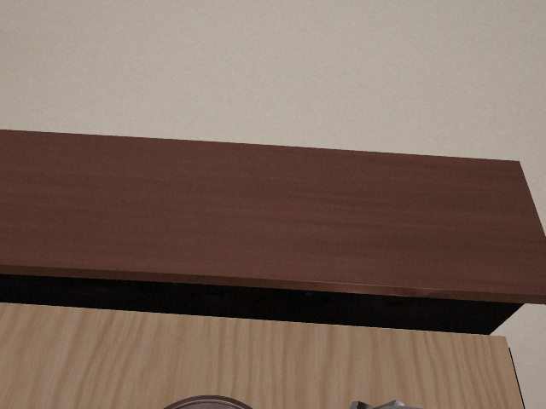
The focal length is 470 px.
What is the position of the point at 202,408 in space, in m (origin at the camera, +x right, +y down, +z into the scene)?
(-0.048, 0.139, 0.320)

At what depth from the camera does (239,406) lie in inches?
12.44

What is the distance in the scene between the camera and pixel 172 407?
313mm

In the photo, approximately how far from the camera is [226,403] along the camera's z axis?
0.318 meters

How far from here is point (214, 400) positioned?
0.319 meters

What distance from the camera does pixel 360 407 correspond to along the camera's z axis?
0.302 metres

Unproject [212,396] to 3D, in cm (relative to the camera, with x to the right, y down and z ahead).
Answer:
(-4.1, 13.1, 32.0)

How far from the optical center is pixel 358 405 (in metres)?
0.304

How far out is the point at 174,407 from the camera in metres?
0.313

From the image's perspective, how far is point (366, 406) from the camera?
301 millimetres

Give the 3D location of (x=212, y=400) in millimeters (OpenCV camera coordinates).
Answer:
(-41, 133, 319)
